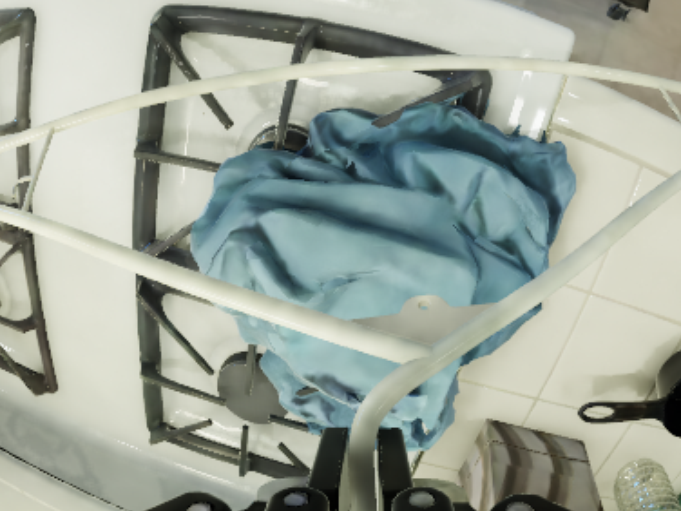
From the wrist cam's point of view, where is the stove grate @ column 158, row 58 relative to the gripper's aim, horizontally and vertically? -> Left: 16.3 centimetres and up: 20.9 centimetres
In gripper-forward terms, how far away is the stove grate @ column 158, row 58 from the tips? -> Around 20.1 centimetres
